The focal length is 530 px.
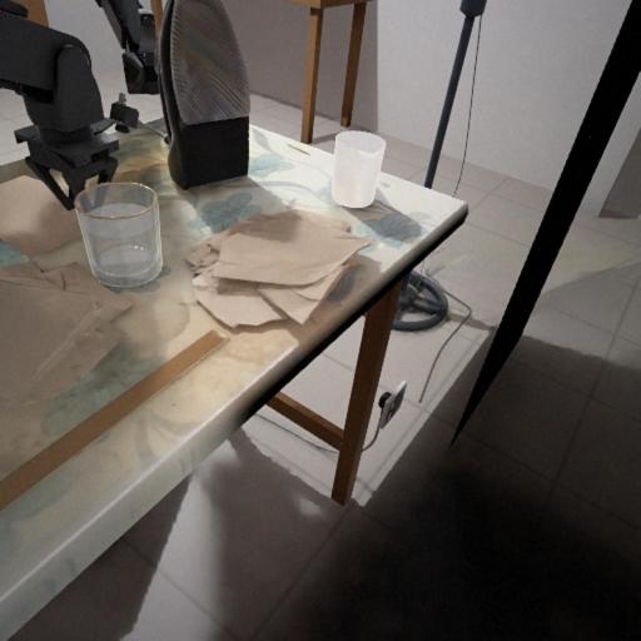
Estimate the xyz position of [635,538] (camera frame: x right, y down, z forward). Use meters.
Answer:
(0.788, 0.547, 1.327)

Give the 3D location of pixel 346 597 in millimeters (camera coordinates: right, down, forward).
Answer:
(56, 602, 1151)

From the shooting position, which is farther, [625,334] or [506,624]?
[625,334]

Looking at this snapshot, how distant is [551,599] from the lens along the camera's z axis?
119.2 centimetres

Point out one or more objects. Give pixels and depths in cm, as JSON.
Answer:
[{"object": "long brown strip", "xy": [133, 396], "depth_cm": 49.6}, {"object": "black iron", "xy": [190, 68], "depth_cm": 73.3}, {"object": "translucent plastic cup", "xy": [351, 153], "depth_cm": 76.9}]

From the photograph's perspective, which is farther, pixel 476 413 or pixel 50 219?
pixel 476 413

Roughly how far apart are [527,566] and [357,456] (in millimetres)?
486

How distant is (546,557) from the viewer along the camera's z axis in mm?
1266

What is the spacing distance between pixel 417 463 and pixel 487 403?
346mm

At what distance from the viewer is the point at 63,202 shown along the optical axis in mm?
666

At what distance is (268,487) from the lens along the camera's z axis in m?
1.340

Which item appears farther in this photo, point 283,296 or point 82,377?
point 283,296

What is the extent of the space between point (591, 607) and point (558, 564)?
0.105m

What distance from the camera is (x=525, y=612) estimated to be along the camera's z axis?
1.163m

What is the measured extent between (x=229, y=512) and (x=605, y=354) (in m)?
1.402

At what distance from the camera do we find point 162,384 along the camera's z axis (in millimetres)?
510

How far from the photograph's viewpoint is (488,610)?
116.0cm

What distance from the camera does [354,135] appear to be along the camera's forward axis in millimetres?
824
